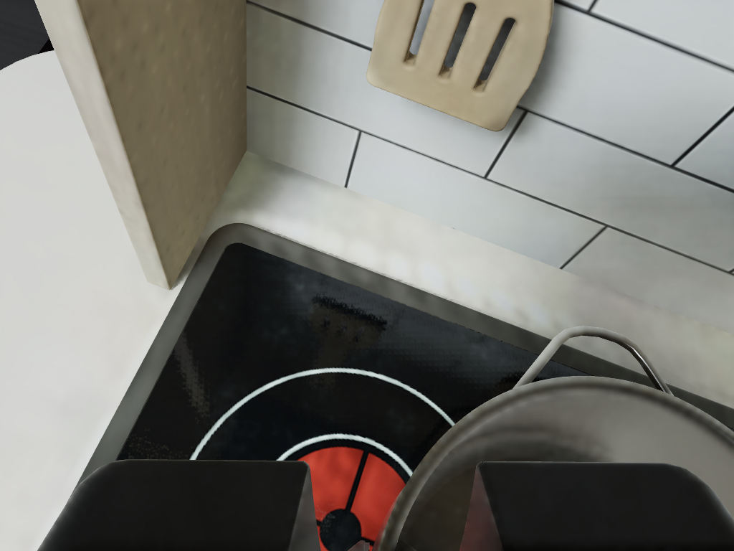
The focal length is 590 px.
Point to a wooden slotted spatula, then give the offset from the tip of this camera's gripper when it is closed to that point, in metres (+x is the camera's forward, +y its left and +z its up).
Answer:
(504, 82), offset (-0.004, -0.032, 0.122)

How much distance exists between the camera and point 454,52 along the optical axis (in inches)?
6.94

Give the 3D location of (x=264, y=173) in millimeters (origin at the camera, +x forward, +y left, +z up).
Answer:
(248, 43, 43)

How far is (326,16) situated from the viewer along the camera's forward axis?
0.180 m

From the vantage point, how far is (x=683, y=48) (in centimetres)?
15.3

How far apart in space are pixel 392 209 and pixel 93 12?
156mm

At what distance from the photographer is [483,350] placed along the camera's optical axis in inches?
8.91

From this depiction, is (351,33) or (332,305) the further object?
(332,305)

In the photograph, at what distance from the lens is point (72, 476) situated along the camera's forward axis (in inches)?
7.39

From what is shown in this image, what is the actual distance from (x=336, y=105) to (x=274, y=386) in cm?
10.3

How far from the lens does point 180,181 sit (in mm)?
187

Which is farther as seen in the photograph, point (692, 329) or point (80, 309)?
point (692, 329)

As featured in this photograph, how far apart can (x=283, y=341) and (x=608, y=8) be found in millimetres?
146

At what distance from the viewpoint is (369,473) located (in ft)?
0.655

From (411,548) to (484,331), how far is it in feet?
0.357

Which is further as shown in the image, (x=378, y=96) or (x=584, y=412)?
(x=378, y=96)

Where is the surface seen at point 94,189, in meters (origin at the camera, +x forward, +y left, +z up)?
(0.231, 0.108, 0.034)

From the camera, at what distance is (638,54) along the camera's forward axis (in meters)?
0.158
